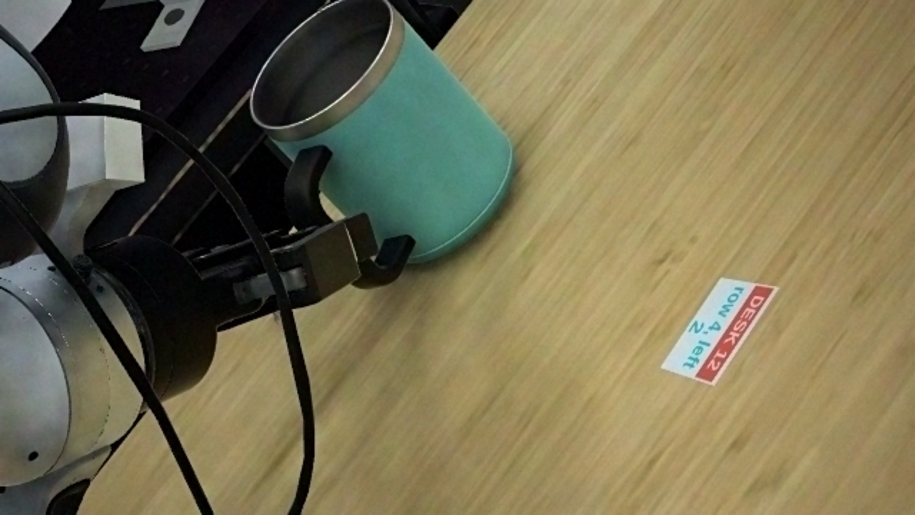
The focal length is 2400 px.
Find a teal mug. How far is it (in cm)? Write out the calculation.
Position in the image: (422, 150)
Edges: (280, 44), (458, 247)
Size in pixels = sqrt((458 - 280)^2 + (247 - 44)^2) = 270 px
Real size: about 14.0 cm
Depth = focal length * real size / size in pixels = 2400 * 14.0 / 270 = 124.4 cm
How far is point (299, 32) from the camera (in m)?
1.232
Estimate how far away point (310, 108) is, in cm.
124.6
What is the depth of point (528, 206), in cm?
121.4
